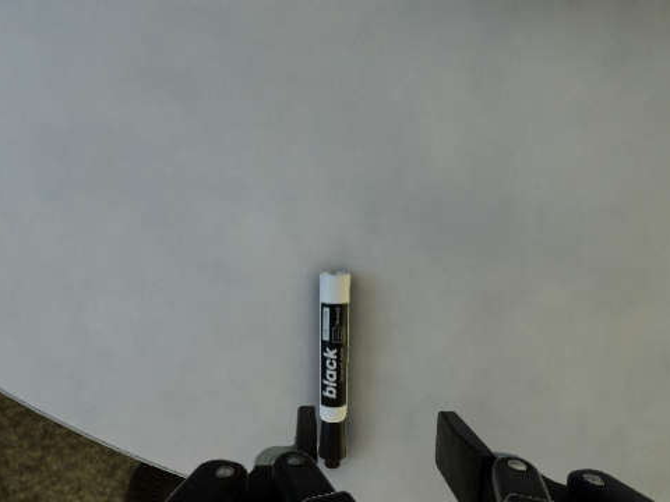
- Find the distance between the black marker at (338, 374) and the camera.
- The black marker at (338, 374) sits about 246 millimetres away.
- Find the distance between the spot at (205, 155) and the camera.
- The spot at (205, 155) sits about 251 millimetres away.
- Find the distance between the spot at (246, 465) and the camera.
- The spot at (246, 465) sits about 260 millimetres away.
- Find the distance between the spot at (14, 320) and the camera.
- The spot at (14, 320) sits about 242 millimetres away.
- Find the distance between the spot at (265, 116) and the camera.
- The spot at (265, 116) sits about 254 millimetres away.
- Find the distance between the spot at (27, 222) and the camera.
- The spot at (27, 222) sits about 241 millimetres away.
- Between the black marker at (338, 374) and the spot at (246, 465), how far is it?
- I get 88 millimetres.
- Measure the straight-line distance from the spot at (265, 116) to the spot at (443, 195).
- It's about 125 millimetres.
